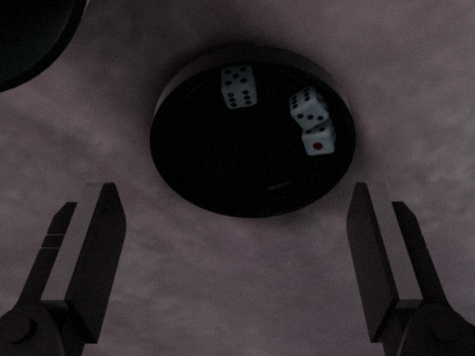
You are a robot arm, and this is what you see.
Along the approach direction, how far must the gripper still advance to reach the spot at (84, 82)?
Estimated 0.060 m.
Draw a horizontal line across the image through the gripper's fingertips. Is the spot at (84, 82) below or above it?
The spot at (84, 82) appears above the gripper's fingertips in the image.
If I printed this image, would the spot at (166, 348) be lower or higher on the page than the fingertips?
The spot at (166, 348) is lower in the image.
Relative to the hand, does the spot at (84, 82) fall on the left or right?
Left for the spot at (84, 82).
